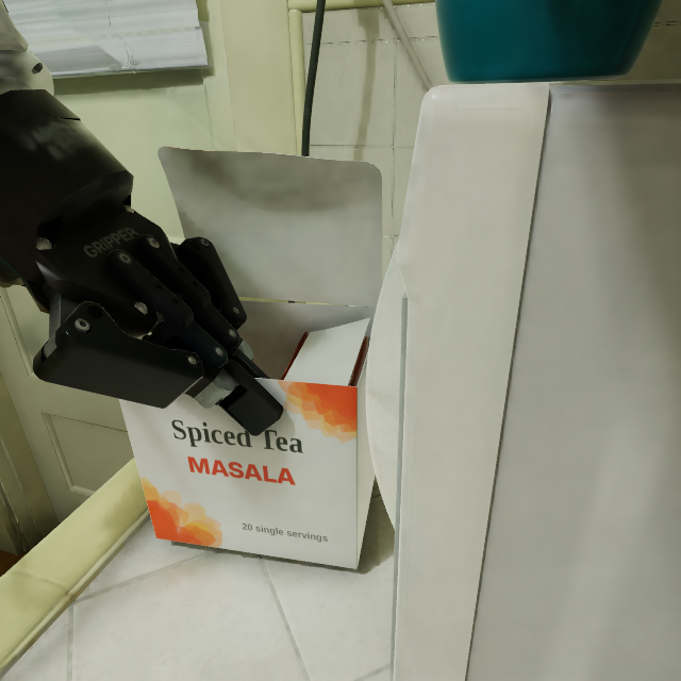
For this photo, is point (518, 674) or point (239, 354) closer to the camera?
point (518, 674)
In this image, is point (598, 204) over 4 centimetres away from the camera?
yep
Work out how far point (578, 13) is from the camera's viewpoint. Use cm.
22.2 centimetres
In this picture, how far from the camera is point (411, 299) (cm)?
11.5 centimetres
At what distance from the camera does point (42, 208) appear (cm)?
19.4 centimetres
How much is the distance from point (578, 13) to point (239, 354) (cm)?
21.8 centimetres
